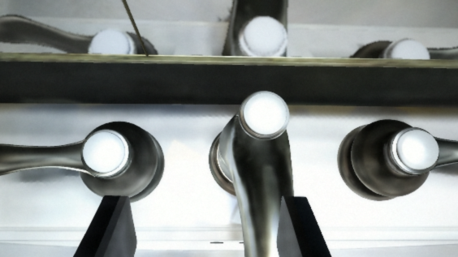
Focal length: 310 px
What's the left-right separation from the fingertips to pixel (177,16)? (Unit: cm) A rough figure will do. Number only. Use signs: + is left.
Answer: +1
By how much should the gripper move forward to bring its tips level with the faucet handle at pixel (95,152)? (Unit: cm) A rough figure will do. Number only.
Answer: 9
How far across, left or right, is the faucet handle at pixel (95,152) from the jaws? (Unit: cm) A rough figure will do. Number only. Use signs: + is left.
Answer: +7
